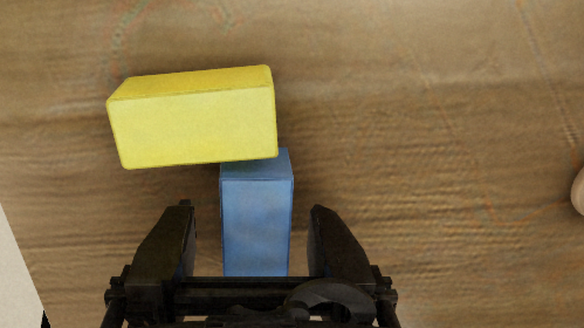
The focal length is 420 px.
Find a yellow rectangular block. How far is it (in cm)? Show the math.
Pixel: (235, 131)
Edge pixels: (111, 125), (274, 110)
Span in the image = √((274 - 111)² + (125 - 110)²) = 164 px
Physical span ≈ 6.0 cm
Distance = focal length × physical span / span in the image = 420 × 6.0 / 164 = 15.4 cm
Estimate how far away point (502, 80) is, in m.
0.18
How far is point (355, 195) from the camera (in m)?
0.20
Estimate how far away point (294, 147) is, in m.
0.19
